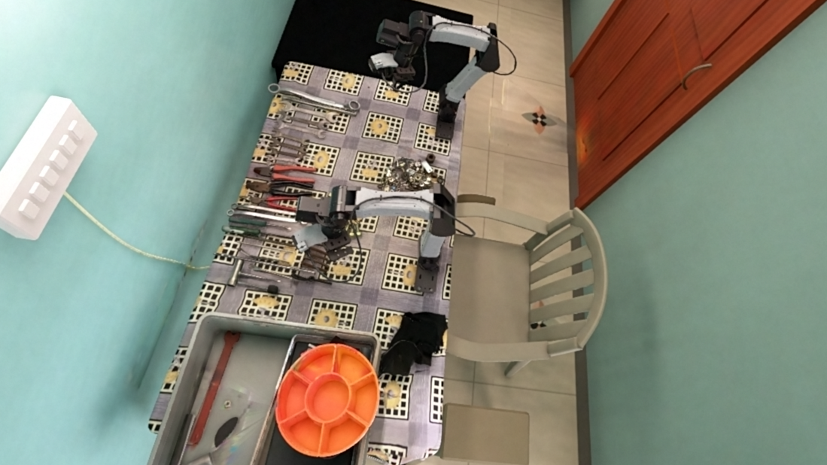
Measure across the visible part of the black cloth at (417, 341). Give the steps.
Actual size ~ 21.1 cm
Opposite edges: (399, 374), (433, 312)
Size in pixels = sqrt((433 - 399)**2 + (374 - 312)**2) = 71 px
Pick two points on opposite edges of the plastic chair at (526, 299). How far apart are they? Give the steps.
Actual size ~ 56.6 cm
Opposite edges: (521, 367), (534, 217)
Size in pixels = sqrt((534 - 521)**2 + (367 - 217)**2) = 151 px
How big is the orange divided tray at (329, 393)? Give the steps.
Actual size ~ 23.8 cm
Opposite edges: (285, 374), (368, 426)
Size in pixels = sqrt((368 - 285)**2 + (426 - 374)**2) = 98 px
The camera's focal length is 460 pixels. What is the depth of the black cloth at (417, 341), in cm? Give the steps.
Depth = focal length * actual size / size in pixels = 460 * 21.1 / 71 = 136.7 cm
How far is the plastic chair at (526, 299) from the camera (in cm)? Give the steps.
Depth = focal length * actual size / size in pixels = 460 * 56.6 / 151 = 172.4 cm
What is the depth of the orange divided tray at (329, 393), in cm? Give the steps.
Depth = focal length * actual size / size in pixels = 460 * 23.8 / 98 = 111.7 cm
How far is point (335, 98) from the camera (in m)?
1.726
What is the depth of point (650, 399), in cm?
167.1
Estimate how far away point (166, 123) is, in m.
1.097
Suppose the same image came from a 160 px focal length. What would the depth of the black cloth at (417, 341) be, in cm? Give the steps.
Depth = focal length * actual size / size in pixels = 160 * 21.1 / 71 = 47.5 cm
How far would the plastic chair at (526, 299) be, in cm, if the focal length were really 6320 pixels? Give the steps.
Depth = focal length * actual size / size in pixels = 6320 * 56.6 / 151 = 2369.0 cm
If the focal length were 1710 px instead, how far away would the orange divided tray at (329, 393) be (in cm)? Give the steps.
Depth = focal length * actual size / size in pixels = 1710 * 23.8 / 98 = 415.3 cm
